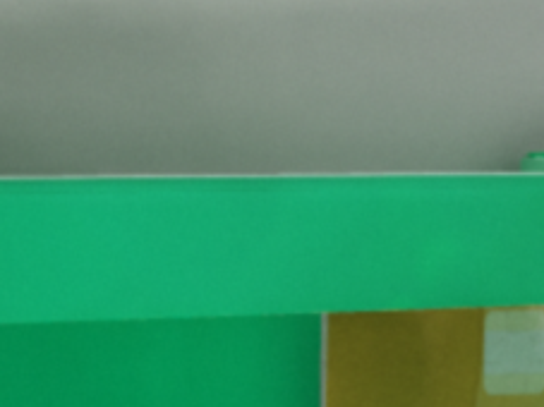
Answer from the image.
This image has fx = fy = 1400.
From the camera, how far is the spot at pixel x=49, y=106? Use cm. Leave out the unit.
18.3

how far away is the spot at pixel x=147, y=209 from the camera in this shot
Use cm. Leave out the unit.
10.7

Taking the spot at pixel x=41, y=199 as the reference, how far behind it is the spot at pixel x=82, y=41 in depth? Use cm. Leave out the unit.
7.8

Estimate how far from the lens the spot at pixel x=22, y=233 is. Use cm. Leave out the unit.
10.5

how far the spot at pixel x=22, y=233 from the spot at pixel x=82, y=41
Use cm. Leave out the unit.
8.2

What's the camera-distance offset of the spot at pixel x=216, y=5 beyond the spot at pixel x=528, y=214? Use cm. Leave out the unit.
7.4

